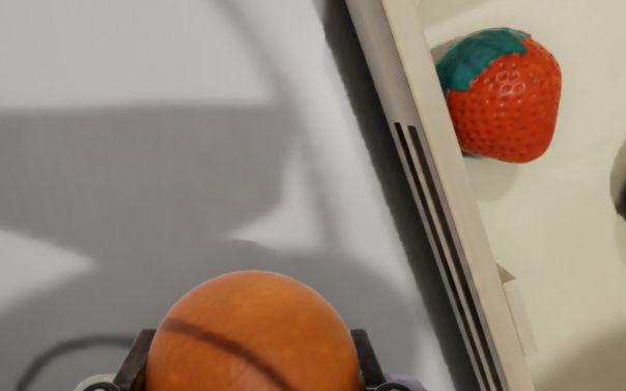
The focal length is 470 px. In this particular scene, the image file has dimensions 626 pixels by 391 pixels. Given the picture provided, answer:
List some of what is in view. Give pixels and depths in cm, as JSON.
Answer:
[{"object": "small red strawberry", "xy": [482, 89], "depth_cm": 16.1}]

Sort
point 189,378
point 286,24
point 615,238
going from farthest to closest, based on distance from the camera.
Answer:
point 615,238 > point 286,24 > point 189,378

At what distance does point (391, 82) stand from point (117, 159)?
11.5 cm

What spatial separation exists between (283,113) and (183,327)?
10.0 centimetres

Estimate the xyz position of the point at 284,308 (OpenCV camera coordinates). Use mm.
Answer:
(-9, 34, 138)

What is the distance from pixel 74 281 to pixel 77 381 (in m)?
0.054

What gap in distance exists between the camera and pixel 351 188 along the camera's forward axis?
20.8cm

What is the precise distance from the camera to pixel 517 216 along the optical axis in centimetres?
21.1

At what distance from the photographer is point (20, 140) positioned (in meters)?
0.193

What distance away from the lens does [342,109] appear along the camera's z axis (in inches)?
7.91

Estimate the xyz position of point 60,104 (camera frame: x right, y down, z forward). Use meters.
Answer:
(-0.105, -0.037, 0.192)

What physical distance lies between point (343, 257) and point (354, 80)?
76 mm

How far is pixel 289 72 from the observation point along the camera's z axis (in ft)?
0.644

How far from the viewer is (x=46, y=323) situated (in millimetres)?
210

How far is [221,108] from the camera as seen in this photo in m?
0.197

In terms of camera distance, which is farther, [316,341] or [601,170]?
[601,170]

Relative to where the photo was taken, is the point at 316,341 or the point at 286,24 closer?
the point at 316,341

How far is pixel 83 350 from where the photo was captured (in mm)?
214
